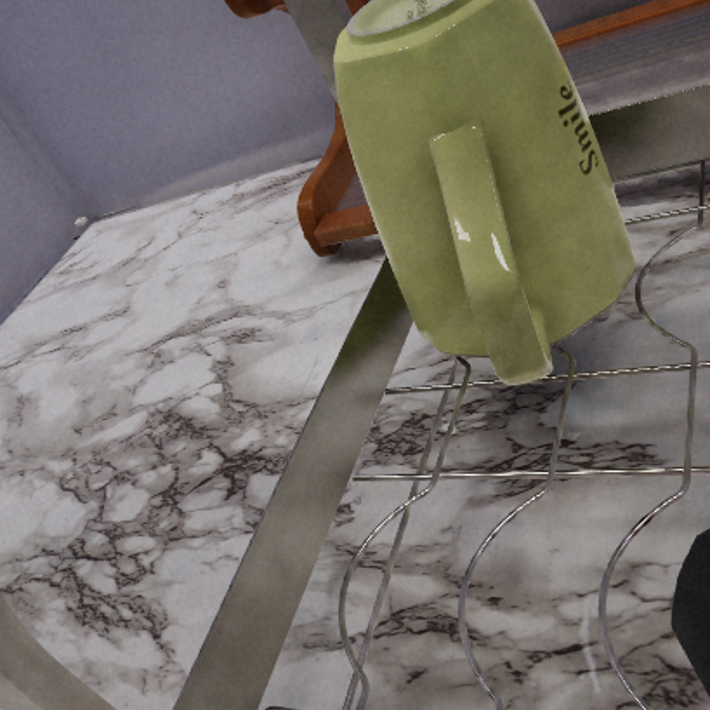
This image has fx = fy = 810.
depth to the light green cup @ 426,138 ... 23.9 cm
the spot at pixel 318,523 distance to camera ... 25.7 cm
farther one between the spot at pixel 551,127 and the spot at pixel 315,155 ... the spot at pixel 315,155
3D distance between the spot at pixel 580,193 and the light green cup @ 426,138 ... 5.4 cm
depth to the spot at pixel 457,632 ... 27.1 cm
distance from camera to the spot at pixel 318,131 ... 68.2 cm
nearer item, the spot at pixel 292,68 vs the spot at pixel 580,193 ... the spot at pixel 580,193
